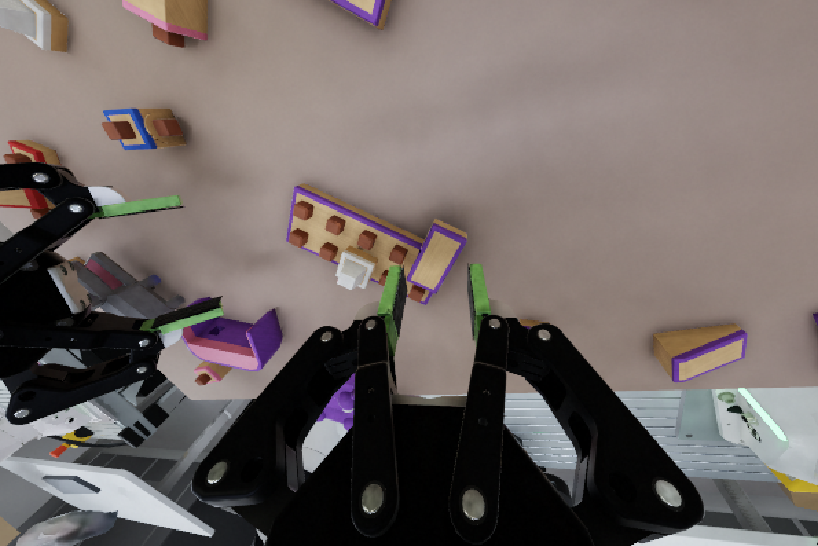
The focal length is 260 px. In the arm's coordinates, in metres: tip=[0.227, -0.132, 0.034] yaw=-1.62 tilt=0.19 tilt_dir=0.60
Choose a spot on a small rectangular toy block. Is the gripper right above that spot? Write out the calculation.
Small rectangular toy block: at (440, 244)
Going straight down, the gripper lands at: (447, 233)
Offset right in the image ~ -0.006 m
Offset up in the image ~ -0.010 m
Image right, in the arm's axes = (cos(yaw), sin(yaw)) = (cos(-1.62), sin(-1.62)) = (-0.049, -0.999)
Image up, in the arm's axes = (-sin(yaw), cos(yaw)) = (0.999, -0.049)
Move = offset right * image right + offset up * image up = -0.006 * (-0.049, -0.999) + (-0.010) * (0.999, -0.049) = (-0.010, 0.006) m
Goal = tip + move = (0.227, -0.132) + (-0.010, 0.006) = (0.217, -0.126) m
Distance to move = sqrt((-0.010)**2 + 0.006**2) = 0.012 m
Lined up (within 0.02 m)? 0.012 < 0.02, so yes
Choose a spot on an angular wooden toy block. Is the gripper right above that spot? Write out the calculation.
Angular wooden toy block: at (183, 11)
Going straight down, the gripper lands at: (447, 233)
Offset right in the image ~ -0.181 m
Offset up in the image ~ 0.163 m
Image right, in the arm's axes = (cos(yaw), sin(yaw)) = (cos(-1.62), sin(-1.62)) = (-0.049, -0.999)
Image up, in the arm's axes = (-sin(yaw), cos(yaw)) = (0.999, -0.049)
Move = offset right * image right + offset up * image up = -0.181 * (-0.049, -0.999) + 0.163 * (0.999, -0.049) = (0.172, 0.173) m
Goal = tip + move = (0.227, -0.132) + (0.172, 0.173) = (0.399, 0.041) m
Distance to move = sqrt(0.172**2 + 0.173**2) = 0.244 m
Lined up (within 0.02 m)? 0.244 >= 0.02, so no
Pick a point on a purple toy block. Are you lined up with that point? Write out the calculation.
Purple toy block: at (237, 336)
Going straight down, the gripper lands at: (447, 233)
Offset right in the image ~ -0.288 m
Offset up in the image ~ -0.158 m
Image right, in the arm's axes = (cos(yaw), sin(yaw)) = (cos(-1.62), sin(-1.62)) = (-0.049, -0.999)
Image up, in the arm's axes = (-sin(yaw), cos(yaw)) = (0.999, -0.049)
Move = offset right * image right + offset up * image up = -0.288 * (-0.049, -0.999) + (-0.158) * (0.999, -0.049) = (-0.144, 0.295) m
Goal = tip + move = (0.227, -0.132) + (-0.144, 0.295) = (0.083, 0.163) m
Distance to move = sqrt((-0.144)**2 + 0.295**2) = 0.328 m
Lined up (within 0.02 m)? 0.328 >= 0.02, so no
